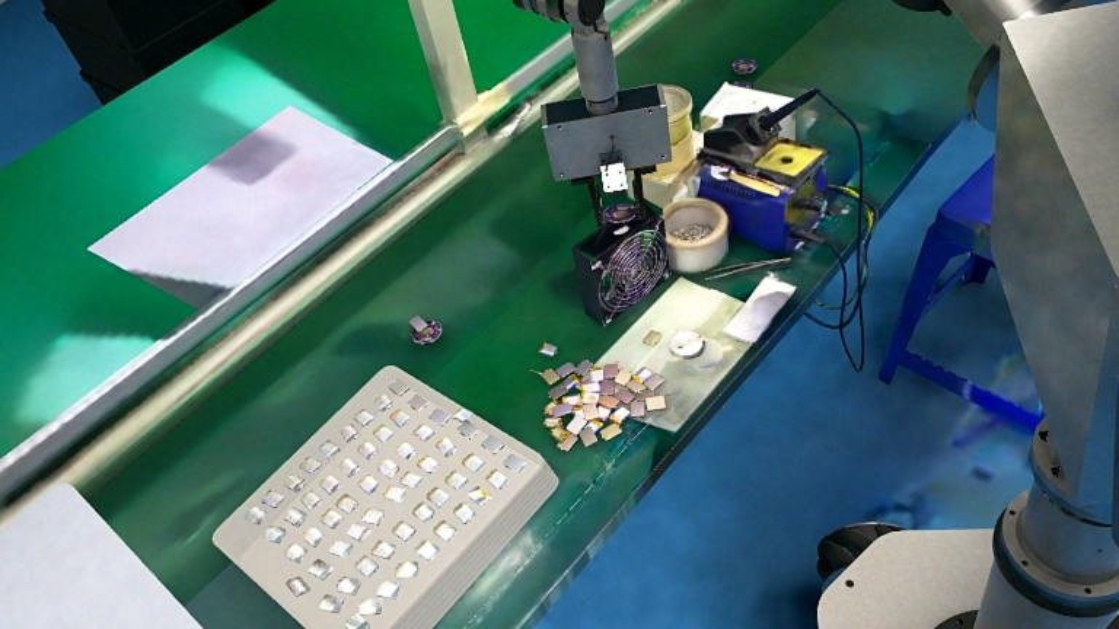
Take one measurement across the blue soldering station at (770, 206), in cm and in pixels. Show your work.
True span ≈ 14.8 cm
Endpoints: (718, 204), (825, 209)
Apparent span = √((825 - 718)² + (209 - 204)²) = 107 px
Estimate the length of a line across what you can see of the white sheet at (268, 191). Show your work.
True span ≈ 41.1 cm
Endpoints: (144, 280), (347, 136)
Apparent span = √((347 - 144)² + (280 - 136)²) = 249 px
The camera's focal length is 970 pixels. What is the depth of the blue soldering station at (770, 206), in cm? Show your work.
Depth = focal length · true span / apparent span = 970 · 14.8 / 107 = 134.2 cm
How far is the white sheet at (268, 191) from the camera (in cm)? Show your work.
Depth = focal length · true span / apparent span = 970 · 41.1 / 249 = 160.1 cm
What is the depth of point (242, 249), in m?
1.502
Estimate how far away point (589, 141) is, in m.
1.121
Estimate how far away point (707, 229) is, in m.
1.417
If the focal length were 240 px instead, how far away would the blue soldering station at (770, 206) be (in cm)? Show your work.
Depth = focal length · true span / apparent span = 240 · 14.8 / 107 = 33.2 cm
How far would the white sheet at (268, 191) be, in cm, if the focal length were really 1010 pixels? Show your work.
Depth = focal length · true span / apparent span = 1010 · 41.1 / 249 = 166.7 cm
